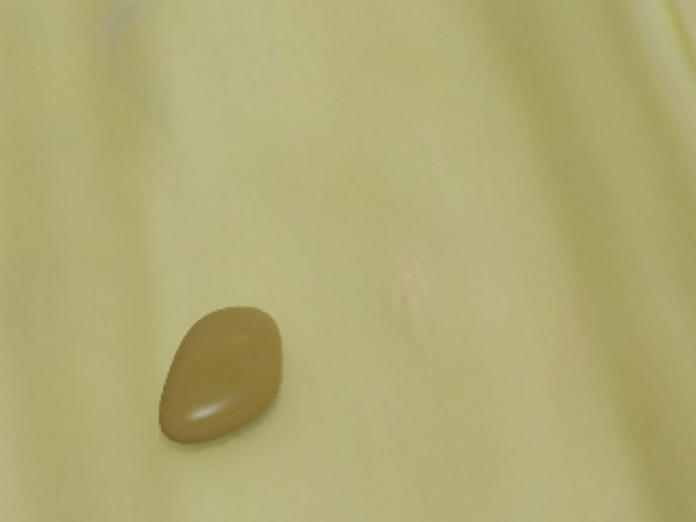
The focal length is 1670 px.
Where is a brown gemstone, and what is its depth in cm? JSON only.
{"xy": [205, 398], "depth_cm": 21.4}
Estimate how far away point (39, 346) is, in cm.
22.4
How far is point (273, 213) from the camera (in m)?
0.237
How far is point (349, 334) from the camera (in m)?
0.227
